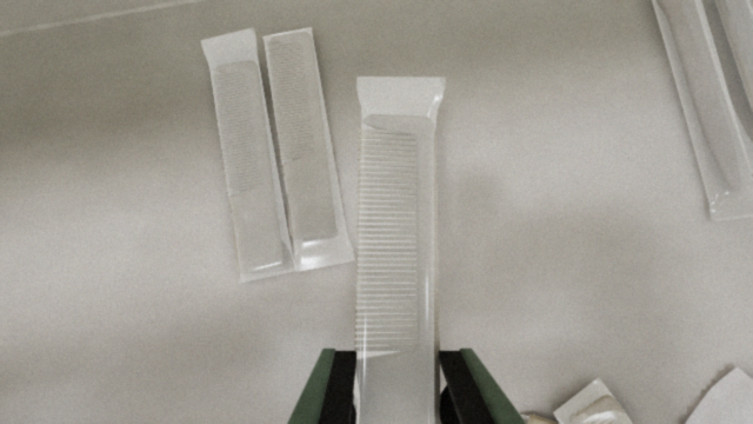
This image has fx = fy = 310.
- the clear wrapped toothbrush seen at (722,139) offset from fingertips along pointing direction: 9 centimeters
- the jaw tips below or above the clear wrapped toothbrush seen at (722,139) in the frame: Below
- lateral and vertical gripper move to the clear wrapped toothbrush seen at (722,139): Right by 20 centimeters and up by 9 centimeters
